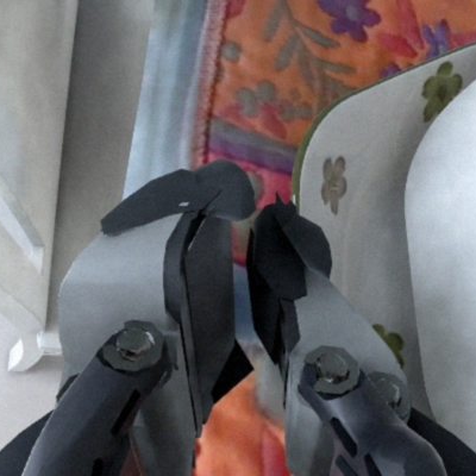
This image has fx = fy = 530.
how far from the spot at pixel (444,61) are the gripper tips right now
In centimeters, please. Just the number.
11.3
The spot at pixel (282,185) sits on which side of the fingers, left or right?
right
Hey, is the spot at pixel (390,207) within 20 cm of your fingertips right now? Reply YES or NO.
YES.
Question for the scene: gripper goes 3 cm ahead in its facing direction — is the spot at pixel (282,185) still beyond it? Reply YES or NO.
YES.
